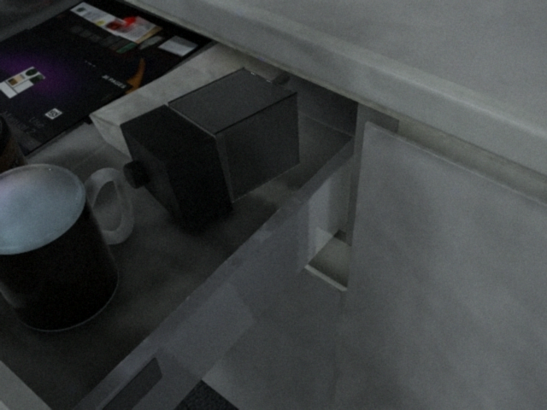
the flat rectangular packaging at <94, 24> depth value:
772 mm
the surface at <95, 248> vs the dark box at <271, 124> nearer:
The surface at <95, 248>
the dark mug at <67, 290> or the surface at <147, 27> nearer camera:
The dark mug at <67, 290>
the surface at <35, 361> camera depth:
445 mm
